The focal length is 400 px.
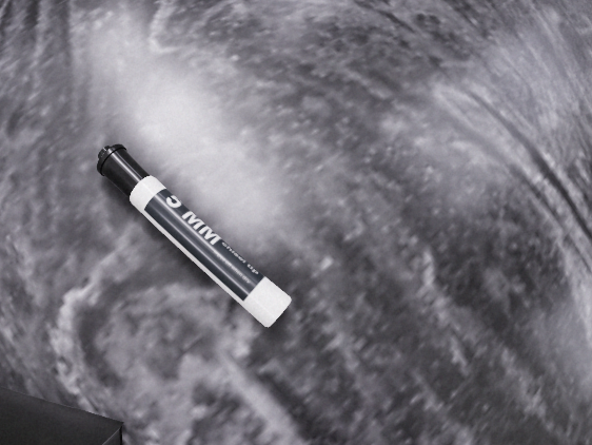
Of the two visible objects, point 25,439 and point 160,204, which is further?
point 160,204

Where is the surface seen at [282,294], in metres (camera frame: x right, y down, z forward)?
(-0.006, 0.033, 0.183)

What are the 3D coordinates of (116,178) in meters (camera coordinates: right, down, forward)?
(-0.088, -0.022, 0.183)

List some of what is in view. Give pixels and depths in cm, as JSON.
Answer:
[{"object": "black white marker", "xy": [200, 239], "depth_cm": 18.0}]

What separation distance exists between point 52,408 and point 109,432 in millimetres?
30

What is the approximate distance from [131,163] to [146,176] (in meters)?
0.01

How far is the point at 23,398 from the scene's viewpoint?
142 millimetres

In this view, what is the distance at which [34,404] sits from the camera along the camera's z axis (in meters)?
0.14

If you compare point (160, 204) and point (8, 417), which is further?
point (160, 204)

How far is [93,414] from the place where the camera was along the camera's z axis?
0.16m

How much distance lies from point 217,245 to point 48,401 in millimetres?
115

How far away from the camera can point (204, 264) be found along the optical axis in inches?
7.11

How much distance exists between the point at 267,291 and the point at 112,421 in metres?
0.10

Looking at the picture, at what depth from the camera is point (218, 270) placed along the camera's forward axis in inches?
7.06

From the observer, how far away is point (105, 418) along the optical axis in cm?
16.1

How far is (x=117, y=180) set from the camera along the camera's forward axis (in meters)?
0.18

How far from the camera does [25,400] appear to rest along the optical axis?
13.9 cm
